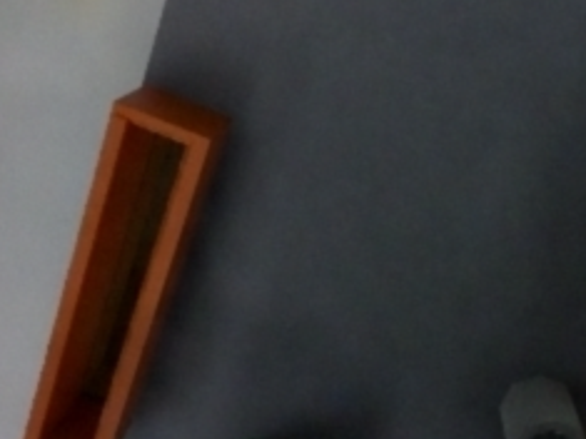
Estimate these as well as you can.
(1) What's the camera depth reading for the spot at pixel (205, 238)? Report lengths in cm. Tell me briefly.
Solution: The depth is 22.2 cm.
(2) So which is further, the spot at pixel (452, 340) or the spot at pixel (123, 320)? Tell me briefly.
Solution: Probably the spot at pixel (123, 320).
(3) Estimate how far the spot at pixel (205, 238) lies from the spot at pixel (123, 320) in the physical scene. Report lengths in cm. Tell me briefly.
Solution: Close to 5.7 cm.
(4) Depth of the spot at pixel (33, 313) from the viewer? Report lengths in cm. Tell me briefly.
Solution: It's 29.1 cm away.
